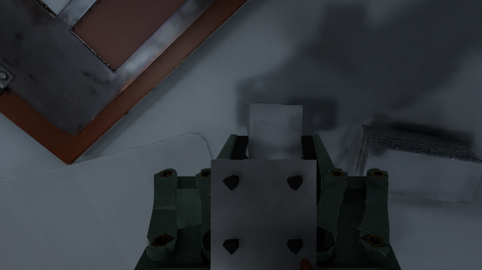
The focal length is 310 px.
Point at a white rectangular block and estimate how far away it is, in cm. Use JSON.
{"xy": [415, 167], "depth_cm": 21.4}
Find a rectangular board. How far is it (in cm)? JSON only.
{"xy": [72, 99], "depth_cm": 21.3}
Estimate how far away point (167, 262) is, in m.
0.104
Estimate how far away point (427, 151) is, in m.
0.216
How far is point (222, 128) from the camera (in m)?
0.240
